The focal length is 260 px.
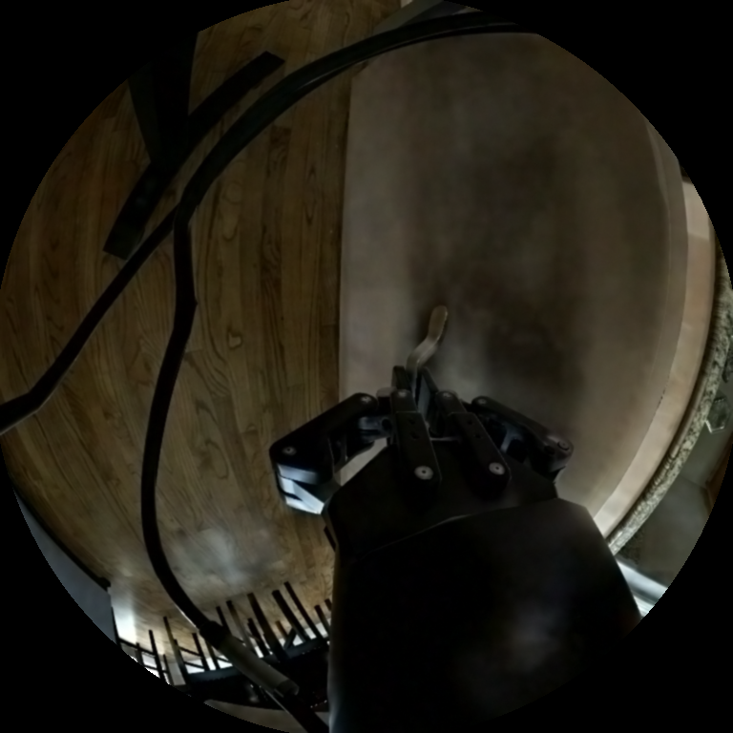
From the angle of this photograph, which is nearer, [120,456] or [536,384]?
[536,384]

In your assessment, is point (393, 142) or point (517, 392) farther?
point (393, 142)

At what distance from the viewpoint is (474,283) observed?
0.441ft

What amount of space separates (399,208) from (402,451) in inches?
6.71

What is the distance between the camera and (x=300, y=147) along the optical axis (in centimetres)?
52.5

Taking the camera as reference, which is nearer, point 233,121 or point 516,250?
point 516,250

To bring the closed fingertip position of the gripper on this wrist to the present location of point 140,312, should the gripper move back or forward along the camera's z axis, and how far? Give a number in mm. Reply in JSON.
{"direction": "forward", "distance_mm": 276}

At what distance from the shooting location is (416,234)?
0.161 m

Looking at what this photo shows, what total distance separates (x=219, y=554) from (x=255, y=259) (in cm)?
114.9

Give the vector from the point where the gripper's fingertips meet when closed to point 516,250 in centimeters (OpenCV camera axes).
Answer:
(4.8, -6.9, -6.4)

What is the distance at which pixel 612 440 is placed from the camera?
0.261 feet

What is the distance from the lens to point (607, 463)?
0.081 metres

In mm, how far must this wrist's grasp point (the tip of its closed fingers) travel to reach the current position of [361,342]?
83

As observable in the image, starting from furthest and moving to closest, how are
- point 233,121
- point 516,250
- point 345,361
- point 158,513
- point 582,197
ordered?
point 158,513, point 233,121, point 345,361, point 516,250, point 582,197

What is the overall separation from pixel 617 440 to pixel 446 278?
135 millimetres

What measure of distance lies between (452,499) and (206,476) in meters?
0.873

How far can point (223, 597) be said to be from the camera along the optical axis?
2.779ft

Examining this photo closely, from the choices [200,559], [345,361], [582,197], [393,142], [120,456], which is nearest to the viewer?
[582,197]

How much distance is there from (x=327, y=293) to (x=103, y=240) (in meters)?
0.662

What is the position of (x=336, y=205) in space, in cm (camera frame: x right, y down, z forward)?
(-8.9, -47.6, 65.8)

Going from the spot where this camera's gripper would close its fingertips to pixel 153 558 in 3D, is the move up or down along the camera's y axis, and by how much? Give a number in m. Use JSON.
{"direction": "down", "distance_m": 0.037}

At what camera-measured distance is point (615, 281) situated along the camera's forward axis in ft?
0.231

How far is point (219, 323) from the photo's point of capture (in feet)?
1.920

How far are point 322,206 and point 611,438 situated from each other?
78.2 cm

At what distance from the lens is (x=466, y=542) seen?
35 millimetres

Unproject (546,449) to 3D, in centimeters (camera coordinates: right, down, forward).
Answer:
(7.6, 3.5, 8.6)

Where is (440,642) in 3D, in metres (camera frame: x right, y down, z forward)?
(0.011, 0.039, 0.020)
